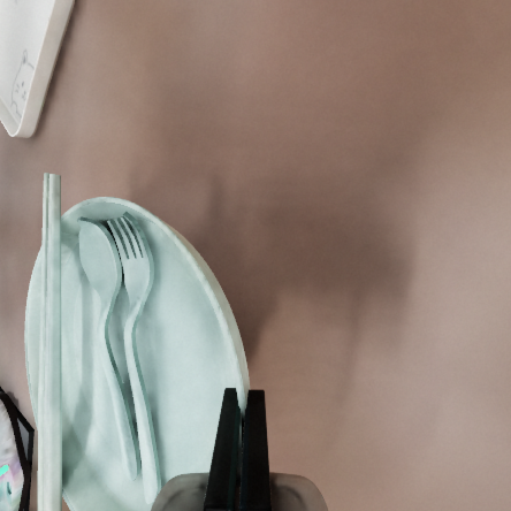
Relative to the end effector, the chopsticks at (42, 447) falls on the left.
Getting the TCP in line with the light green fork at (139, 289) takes 2.4 inches left and 1.5 inches up.
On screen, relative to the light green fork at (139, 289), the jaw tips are lower.
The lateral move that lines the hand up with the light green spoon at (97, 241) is 3.7 inches left.
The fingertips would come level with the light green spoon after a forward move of 2.1 inches.
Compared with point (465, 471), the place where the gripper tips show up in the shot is higher.
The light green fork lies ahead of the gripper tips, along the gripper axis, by 1.5 inches.
